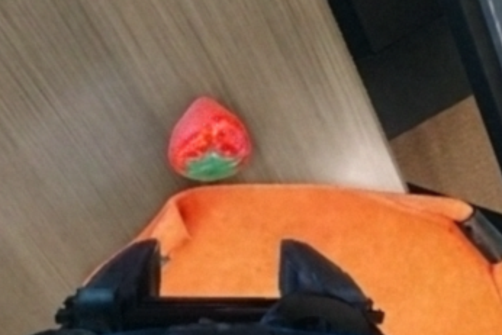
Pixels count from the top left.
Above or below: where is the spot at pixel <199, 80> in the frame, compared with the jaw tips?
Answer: In the frame, the spot at pixel <199, 80> is above the jaw tips.
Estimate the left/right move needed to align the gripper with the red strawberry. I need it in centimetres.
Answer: About 0.6 cm to the left, I think.
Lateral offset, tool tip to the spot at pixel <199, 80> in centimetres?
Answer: Just about 1.1 cm to the left.
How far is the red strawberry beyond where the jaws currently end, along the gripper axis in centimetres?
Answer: Approx. 1.6 cm.
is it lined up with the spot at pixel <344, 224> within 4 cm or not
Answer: nope
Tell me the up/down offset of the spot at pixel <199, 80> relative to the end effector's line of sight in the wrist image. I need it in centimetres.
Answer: Move 8.2 cm up.
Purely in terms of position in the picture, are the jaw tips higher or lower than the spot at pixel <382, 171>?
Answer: The jaw tips are lower in the picture.
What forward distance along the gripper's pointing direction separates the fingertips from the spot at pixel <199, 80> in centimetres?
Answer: 5.8 cm or so.
